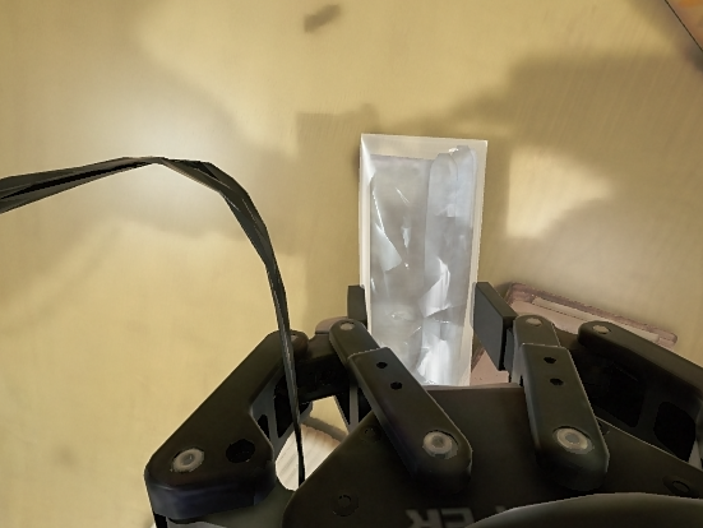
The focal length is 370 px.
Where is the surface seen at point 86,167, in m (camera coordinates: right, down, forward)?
(-0.057, -0.021, 0.081)

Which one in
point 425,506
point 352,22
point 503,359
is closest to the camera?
point 425,506

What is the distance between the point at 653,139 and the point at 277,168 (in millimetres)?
203

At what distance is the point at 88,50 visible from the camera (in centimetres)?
18.9

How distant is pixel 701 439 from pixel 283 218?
0.187 metres

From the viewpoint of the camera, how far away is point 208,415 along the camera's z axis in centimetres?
8.7

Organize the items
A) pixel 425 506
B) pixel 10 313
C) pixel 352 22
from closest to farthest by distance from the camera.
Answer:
pixel 425 506, pixel 352 22, pixel 10 313

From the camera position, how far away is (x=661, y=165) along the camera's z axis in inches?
7.84

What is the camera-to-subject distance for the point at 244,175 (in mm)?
206

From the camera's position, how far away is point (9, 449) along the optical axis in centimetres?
26.9

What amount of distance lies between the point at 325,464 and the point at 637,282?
23.0 centimetres

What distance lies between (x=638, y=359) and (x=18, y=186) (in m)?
0.153

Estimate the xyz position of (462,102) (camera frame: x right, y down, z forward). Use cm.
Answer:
(5.8, -8.5, 19.2)

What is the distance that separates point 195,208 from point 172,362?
10.3 cm

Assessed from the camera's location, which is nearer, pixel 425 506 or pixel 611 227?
pixel 425 506

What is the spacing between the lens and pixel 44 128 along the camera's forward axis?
201 millimetres

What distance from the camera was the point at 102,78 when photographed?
193 mm

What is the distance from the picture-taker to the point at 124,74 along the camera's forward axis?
192 mm

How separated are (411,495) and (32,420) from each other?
30.4 centimetres

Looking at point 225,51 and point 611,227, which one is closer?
point 225,51

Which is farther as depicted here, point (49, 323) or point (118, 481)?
point (118, 481)

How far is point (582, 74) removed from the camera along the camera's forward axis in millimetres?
186

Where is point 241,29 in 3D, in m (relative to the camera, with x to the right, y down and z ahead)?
(-0.055, -0.117, 0.184)
